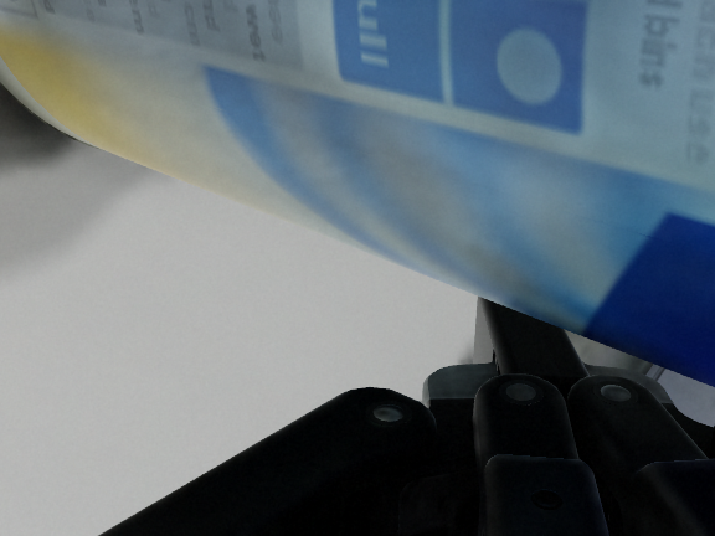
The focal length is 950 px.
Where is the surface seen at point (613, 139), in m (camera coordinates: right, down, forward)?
(0.024, -0.012, 0.089)

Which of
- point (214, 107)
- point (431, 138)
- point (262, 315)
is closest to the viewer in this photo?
point (431, 138)

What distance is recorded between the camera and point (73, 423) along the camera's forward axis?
0.783ft

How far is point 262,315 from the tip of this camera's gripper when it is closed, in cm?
11.5

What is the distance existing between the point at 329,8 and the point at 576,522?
0.205 feet

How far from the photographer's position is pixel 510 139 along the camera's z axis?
0.322 feet

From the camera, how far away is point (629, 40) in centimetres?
8.4

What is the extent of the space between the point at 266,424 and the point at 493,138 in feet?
0.666

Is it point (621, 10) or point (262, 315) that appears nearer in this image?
point (621, 10)

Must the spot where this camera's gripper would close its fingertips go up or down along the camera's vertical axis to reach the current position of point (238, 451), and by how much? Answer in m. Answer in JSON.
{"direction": "down", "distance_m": 0.042}

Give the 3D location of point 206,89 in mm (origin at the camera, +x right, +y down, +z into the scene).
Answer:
(-21, -25, 136)

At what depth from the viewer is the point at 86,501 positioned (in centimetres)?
24.9

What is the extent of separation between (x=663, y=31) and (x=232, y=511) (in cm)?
6.3

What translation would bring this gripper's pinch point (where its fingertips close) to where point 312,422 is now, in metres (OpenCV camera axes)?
(-0.032, 0.007, -0.055)

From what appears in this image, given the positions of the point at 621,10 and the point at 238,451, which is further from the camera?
the point at 238,451

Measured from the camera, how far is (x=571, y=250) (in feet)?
0.335

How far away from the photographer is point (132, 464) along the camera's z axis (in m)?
0.256

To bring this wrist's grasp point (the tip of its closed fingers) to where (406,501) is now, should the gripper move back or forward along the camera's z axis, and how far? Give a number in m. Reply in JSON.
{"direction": "back", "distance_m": 0.054}

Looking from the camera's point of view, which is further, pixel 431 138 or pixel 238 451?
pixel 238 451

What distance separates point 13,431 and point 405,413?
139 millimetres

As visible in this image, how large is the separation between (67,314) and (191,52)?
0.113 metres

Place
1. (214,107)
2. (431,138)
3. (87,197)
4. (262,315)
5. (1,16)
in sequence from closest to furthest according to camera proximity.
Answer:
(431,138)
(214,107)
(1,16)
(87,197)
(262,315)

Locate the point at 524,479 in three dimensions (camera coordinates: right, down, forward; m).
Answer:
(0.018, 0.022, 0.101)

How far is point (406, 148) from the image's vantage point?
0.111 meters

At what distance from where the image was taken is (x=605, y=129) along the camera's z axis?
0.089 m

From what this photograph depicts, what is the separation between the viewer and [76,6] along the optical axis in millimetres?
151

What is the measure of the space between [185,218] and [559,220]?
0.159 metres
